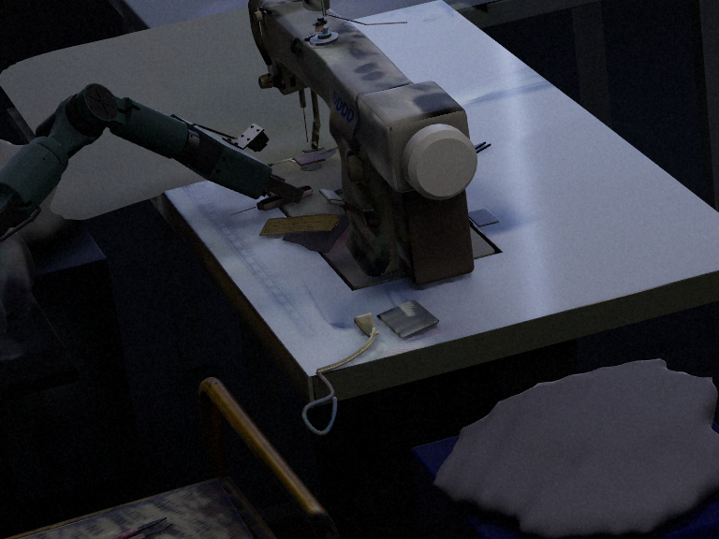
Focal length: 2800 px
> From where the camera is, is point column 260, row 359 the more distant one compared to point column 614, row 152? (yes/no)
yes
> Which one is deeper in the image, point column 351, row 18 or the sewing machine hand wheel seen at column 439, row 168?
point column 351, row 18
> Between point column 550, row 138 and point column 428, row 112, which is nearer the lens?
point column 428, row 112
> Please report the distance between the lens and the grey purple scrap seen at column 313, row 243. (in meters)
about 3.29 metres
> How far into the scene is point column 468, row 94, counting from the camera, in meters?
about 3.69 metres
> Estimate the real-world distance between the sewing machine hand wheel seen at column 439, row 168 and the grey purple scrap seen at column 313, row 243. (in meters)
about 0.33 metres
